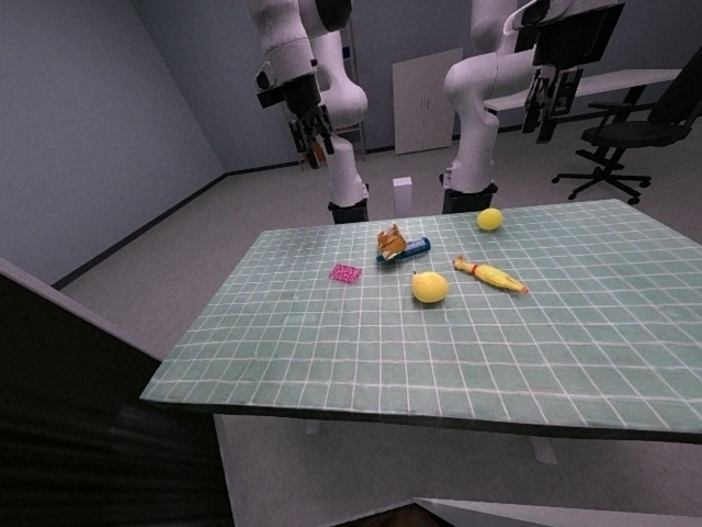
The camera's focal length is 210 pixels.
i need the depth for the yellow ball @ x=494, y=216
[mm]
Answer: 594 mm.
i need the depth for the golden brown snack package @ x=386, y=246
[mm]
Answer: 530 mm.
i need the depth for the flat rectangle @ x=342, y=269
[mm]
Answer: 614 mm.
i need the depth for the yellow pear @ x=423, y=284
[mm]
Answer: 446 mm.
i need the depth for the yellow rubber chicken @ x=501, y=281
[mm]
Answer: 464 mm.
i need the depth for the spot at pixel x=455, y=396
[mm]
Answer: 343 mm.
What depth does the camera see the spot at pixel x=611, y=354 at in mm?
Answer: 349 mm.
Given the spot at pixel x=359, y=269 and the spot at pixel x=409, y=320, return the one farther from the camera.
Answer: The spot at pixel x=359, y=269.
